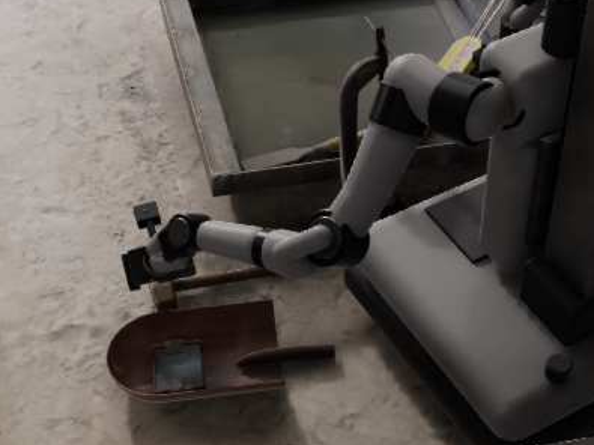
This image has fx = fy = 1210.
the point at 136,39-the point at 468,399 closer to camera: The point at 468,399.
the point at 382,44 z-depth: 2.2 m.
depth at the point at 239,293: 2.3 m.
